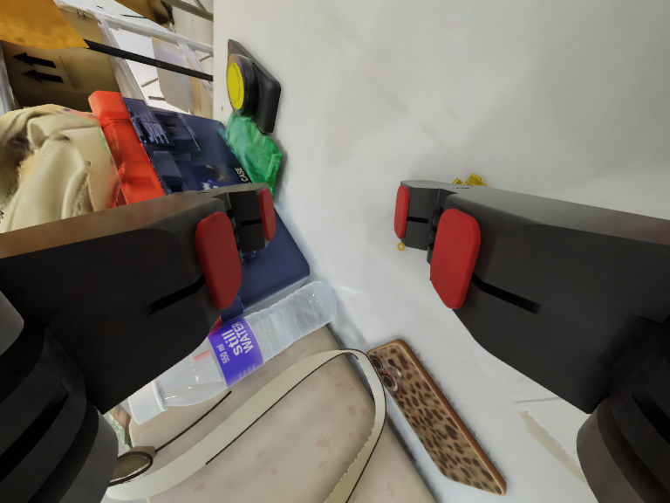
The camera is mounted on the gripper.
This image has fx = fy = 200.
How much distance separates the camera from the clear water bottle at pixel x=230, y=344 in cm? Roughly is fine. Spell it out.
twenty-one centimetres
How much farther off is the green plastic bag at pixel x=256, y=155 than the leopard print phone at pixel x=396, y=376 in cm? Roughly is fine. Spell it out.
six centimetres
So how far is the green plastic bag at pixel x=256, y=155 from the leopard print phone at pixel x=396, y=376 in cm? Roughly is fine. Spell it out.
thirty-four centimetres
Camera distance of the point at x=246, y=413 in cm? Roughly is fine. Spell it out.
twenty-one centimetres
Is it more than 30 centimetres from the camera to the point at x=169, y=478? (yes/no)
no
